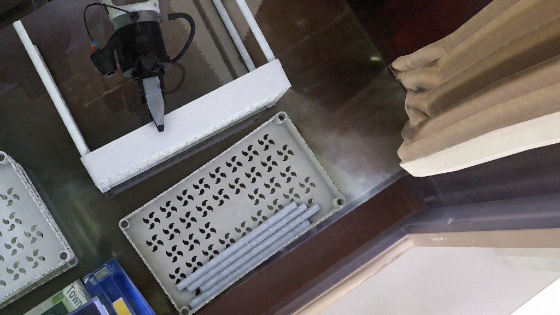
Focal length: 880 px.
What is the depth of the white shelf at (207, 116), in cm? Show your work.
Physical size ≈ 34.6 cm
Endpoints: (90, 175), (286, 77)
Apparent size = √((286 - 90)² + (175 - 77)²) = 219 px
Depth = focal length · physical size / apparent size = 880 · 34.6 / 219 = 139.0 cm
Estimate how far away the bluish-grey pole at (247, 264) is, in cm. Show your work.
Physical size ≈ 25.6 cm
Endpoints: (190, 306), (308, 221)
Apparent size = √((308 - 190)² + (306 - 221)²) = 145 px
Depth = focal length · physical size / apparent size = 880 · 25.6 / 145 = 155.4 cm
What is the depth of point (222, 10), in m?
1.609
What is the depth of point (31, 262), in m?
1.420
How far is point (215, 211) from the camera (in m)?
1.576
